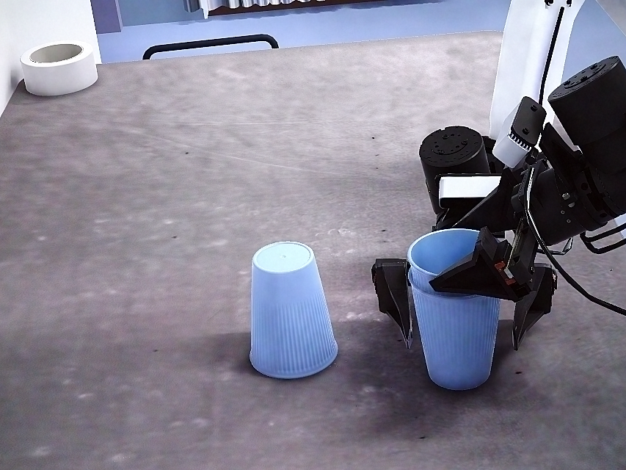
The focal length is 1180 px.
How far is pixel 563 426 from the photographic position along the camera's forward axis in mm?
984

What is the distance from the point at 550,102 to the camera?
0.895 metres

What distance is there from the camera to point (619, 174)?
89.2cm

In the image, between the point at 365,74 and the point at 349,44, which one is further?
the point at 349,44

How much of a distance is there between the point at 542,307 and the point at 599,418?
0.133 m

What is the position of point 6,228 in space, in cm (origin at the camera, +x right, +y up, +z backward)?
(-35.9, 0.8, -138.4)

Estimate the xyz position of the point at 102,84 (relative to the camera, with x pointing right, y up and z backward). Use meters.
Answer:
(-0.315, 0.226, -1.765)

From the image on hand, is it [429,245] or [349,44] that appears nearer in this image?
[429,245]

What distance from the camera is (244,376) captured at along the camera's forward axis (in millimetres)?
1085

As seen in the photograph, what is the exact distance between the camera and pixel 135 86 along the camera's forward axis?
5.727 ft

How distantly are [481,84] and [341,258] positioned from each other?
492mm

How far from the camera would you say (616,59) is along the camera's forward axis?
2.904ft

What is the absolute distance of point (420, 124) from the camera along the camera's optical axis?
60.65 inches

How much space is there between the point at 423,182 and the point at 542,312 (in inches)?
13.61

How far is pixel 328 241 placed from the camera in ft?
4.238

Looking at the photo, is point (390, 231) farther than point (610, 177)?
Yes

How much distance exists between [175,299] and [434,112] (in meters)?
0.521
